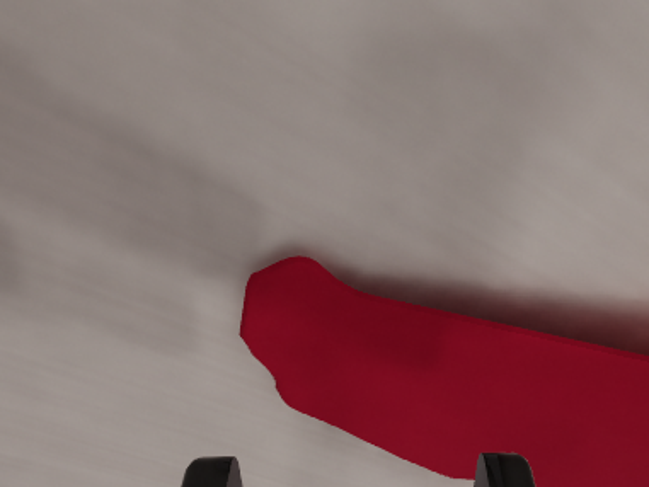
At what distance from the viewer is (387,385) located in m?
0.125

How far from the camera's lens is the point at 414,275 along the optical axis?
0.110 meters

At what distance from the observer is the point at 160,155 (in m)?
0.094

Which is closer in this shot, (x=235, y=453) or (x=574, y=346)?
(x=574, y=346)

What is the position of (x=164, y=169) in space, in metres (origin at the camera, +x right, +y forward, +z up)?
(-0.023, 0.096, 0.011)

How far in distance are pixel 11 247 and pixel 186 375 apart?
1.63 inches

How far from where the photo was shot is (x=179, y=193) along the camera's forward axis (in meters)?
0.099

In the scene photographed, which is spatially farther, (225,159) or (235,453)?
(235,453)

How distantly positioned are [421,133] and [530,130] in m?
0.015

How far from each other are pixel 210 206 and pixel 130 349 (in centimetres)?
4.0

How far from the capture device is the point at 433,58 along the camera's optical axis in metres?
0.083

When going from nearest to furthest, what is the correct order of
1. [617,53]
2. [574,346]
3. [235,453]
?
1. [617,53]
2. [574,346]
3. [235,453]

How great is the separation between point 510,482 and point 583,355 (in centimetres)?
3.6

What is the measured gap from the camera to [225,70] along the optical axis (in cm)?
8.5

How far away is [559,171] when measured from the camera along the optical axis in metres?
0.095

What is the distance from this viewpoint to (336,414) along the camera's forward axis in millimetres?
134

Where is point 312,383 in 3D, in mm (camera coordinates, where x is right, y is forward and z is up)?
(-2, 128, -28)

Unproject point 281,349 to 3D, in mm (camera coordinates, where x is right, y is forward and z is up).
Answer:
(-8, 121, -20)

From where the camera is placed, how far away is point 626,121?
8.9 centimetres

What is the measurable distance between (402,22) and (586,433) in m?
0.092

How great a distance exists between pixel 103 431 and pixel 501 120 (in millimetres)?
109

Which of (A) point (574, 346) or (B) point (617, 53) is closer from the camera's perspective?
(B) point (617, 53)

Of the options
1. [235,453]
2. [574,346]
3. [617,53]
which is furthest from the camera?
[235,453]
